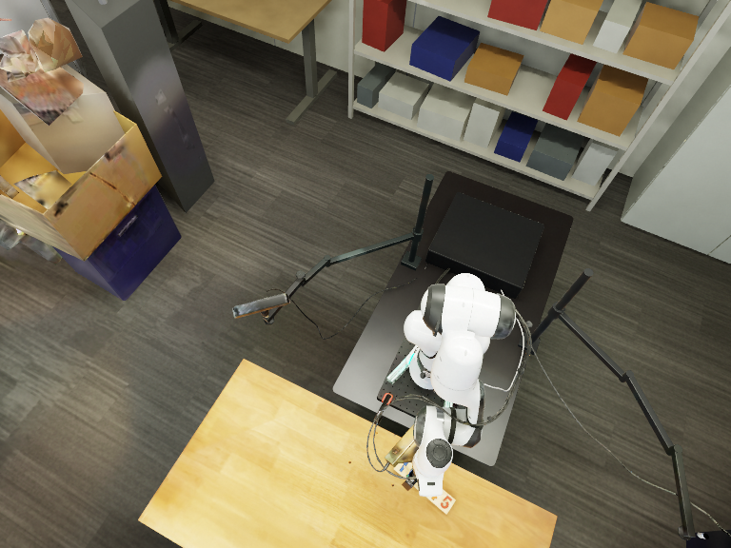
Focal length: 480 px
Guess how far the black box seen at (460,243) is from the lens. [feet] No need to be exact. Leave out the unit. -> 6
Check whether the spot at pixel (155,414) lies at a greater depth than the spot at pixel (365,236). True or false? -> false
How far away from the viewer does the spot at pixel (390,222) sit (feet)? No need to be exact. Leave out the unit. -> 10
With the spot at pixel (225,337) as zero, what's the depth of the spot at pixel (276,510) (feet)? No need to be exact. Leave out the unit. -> -4
